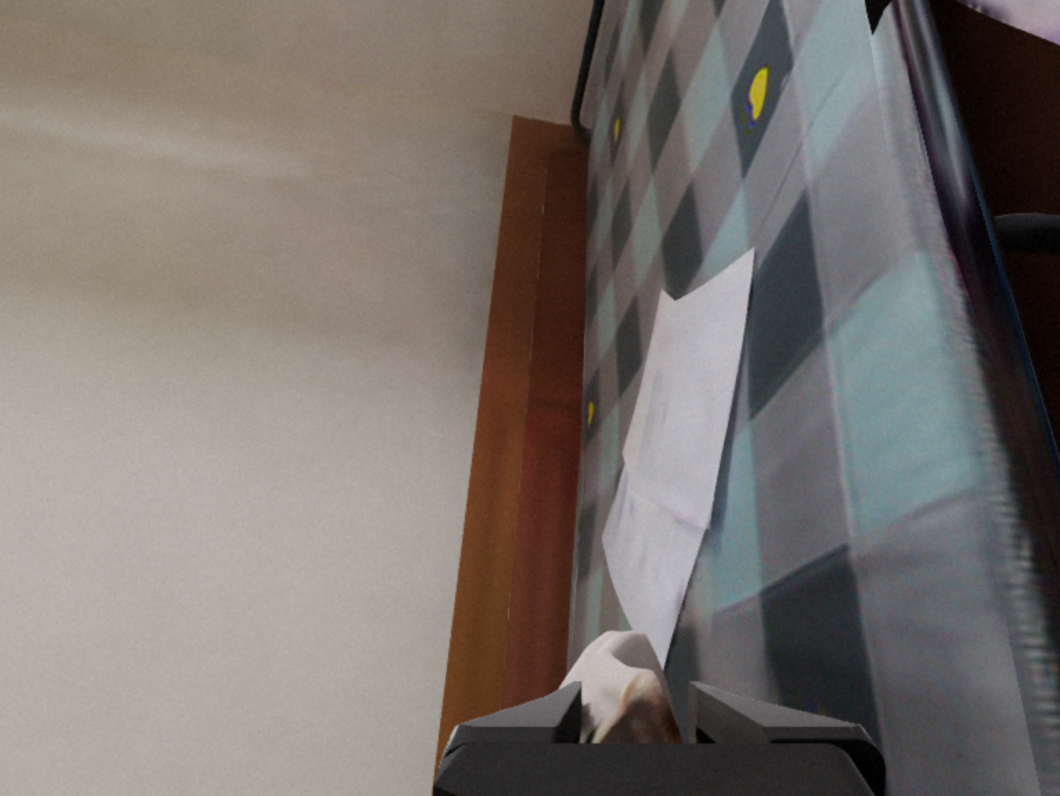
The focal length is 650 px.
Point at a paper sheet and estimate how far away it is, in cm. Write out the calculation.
Position in the image: (670, 433)
Edge pixels: (667, 511), (708, 281)
Apparent size = √((708 - 667)² + (511 - 281)²) = 234 px
True size ≈ 21.3 cm
Distance from the camera = focal length · true size / apparent size = 650 · 21.3 / 234 = 59.2 cm
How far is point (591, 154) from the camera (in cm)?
133.5
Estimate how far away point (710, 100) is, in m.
0.640
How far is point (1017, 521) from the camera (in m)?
0.223
